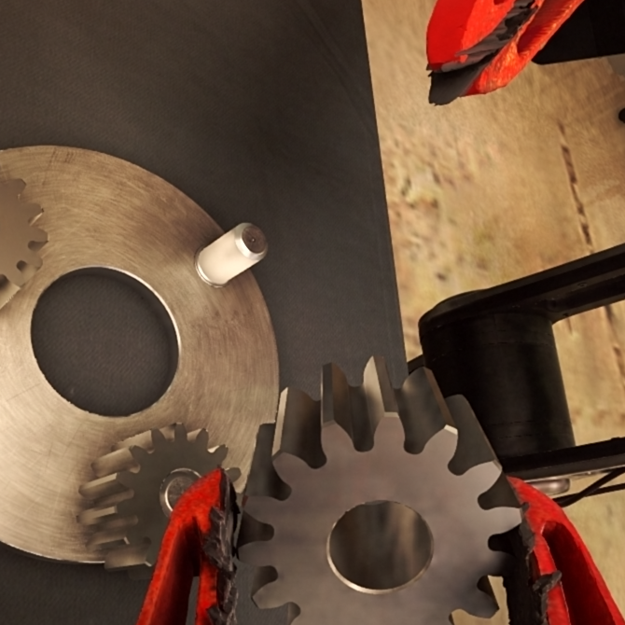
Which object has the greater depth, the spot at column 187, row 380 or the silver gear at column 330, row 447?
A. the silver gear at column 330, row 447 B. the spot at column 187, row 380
B
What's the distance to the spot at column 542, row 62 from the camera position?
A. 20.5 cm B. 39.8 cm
A
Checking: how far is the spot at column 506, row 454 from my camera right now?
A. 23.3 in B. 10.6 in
A
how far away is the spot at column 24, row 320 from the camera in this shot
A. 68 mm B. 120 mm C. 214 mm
C
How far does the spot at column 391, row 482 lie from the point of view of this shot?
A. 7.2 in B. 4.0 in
B
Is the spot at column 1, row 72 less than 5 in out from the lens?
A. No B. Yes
A
